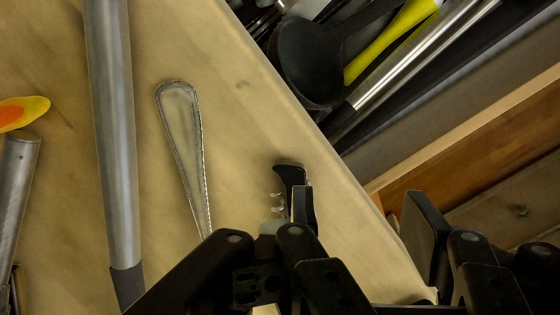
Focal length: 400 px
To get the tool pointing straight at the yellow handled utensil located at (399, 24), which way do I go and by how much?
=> right by 7.1 cm, up by 7.4 cm
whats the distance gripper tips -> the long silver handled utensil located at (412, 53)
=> 22.4 cm
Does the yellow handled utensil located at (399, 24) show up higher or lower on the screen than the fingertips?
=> higher
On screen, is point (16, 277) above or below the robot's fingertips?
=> below
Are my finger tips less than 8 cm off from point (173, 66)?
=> no
